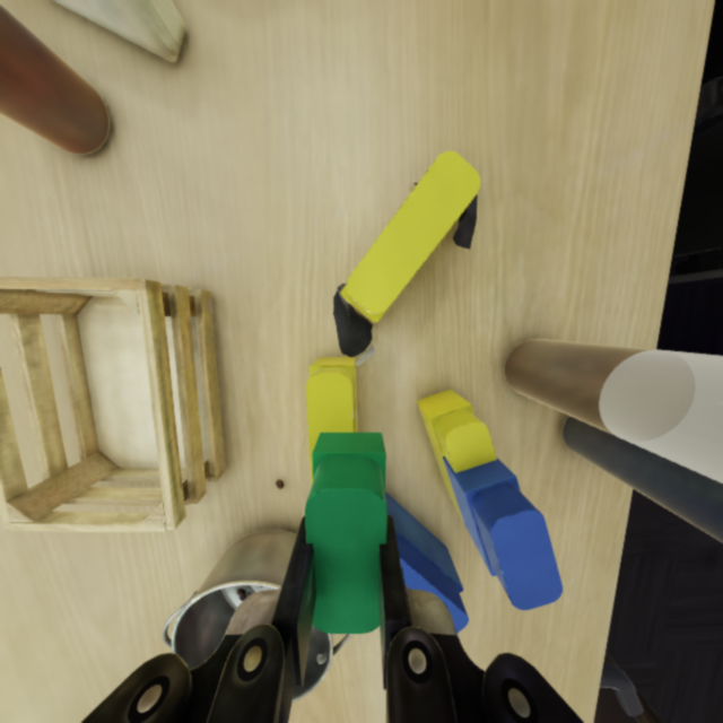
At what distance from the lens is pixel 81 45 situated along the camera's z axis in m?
0.162

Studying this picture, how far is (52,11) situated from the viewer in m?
0.159

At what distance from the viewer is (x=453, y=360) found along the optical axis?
0.201 metres

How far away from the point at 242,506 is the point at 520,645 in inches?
12.91

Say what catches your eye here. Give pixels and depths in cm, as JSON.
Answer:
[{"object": "red brown sauce bottle", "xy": [54, 90], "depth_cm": 13.8}, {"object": "yellow toy block", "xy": [399, 237], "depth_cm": 12.9}, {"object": "wooden basket", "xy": [130, 364], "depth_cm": 19.4}, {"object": "green toy block", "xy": [341, 603], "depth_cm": 8.6}, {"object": "blue toy block", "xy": [507, 550], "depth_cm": 12.0}]

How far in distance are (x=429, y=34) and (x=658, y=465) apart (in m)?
0.318

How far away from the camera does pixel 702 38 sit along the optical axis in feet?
0.544

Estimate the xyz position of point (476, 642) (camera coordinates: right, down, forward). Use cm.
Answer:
(12.1, 29.7, 25.1)

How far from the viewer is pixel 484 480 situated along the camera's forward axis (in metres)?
0.141

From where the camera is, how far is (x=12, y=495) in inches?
6.07

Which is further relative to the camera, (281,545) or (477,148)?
(281,545)

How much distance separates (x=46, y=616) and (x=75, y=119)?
44.0 cm

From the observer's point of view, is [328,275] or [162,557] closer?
[328,275]

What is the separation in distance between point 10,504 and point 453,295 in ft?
1.096

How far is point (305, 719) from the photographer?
0.266m

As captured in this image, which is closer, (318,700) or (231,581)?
(231,581)

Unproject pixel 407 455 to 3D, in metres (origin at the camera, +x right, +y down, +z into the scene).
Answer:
(0.041, 0.085, 0.215)

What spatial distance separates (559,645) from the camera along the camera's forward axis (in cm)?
25.4
